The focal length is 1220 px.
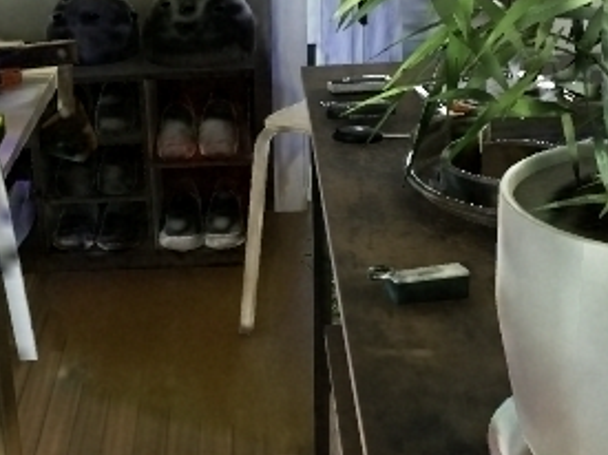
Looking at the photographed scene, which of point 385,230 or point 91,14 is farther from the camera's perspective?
point 91,14

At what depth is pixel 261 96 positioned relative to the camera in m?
3.03

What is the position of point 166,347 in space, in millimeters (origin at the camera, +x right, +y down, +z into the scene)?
(-275, 242, 2447)

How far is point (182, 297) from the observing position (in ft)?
8.75

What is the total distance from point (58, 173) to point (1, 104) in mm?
1430

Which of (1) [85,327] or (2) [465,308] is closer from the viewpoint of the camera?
(2) [465,308]

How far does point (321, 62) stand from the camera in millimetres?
3197

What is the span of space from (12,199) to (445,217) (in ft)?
1.34

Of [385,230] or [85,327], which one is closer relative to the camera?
[385,230]

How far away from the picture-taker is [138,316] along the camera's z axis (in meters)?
2.58

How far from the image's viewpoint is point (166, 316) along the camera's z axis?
2.58 metres

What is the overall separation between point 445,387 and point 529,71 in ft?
0.98

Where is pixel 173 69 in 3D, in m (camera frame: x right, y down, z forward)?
(-0.282, -0.342, 2.645)

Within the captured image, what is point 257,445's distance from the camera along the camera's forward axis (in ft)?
6.93

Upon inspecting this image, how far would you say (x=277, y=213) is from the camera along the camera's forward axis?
10.239ft

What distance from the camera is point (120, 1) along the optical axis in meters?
2.72

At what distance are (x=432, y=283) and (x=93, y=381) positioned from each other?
1537mm
